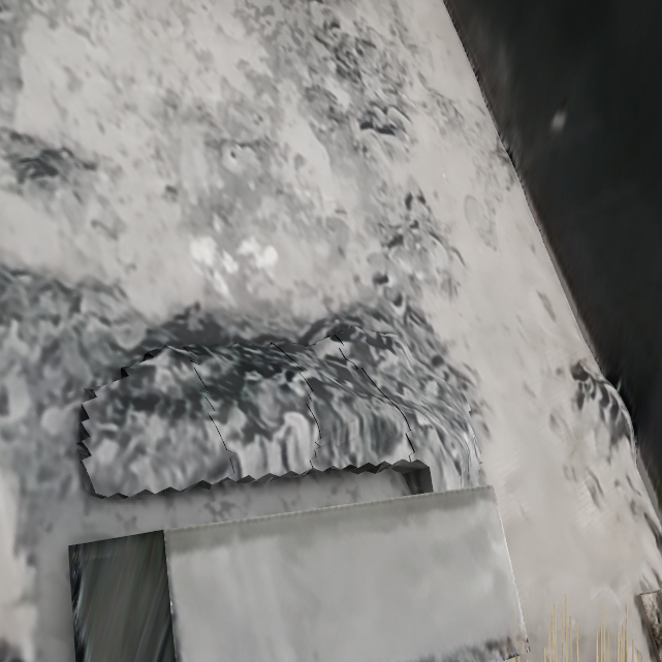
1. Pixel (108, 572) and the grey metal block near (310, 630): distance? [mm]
About 86 mm.
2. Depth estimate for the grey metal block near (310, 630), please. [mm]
About 368 mm.
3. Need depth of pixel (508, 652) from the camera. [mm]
About 437 mm.
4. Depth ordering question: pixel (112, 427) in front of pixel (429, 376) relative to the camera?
Yes.
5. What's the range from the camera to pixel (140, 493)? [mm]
About 422 mm.
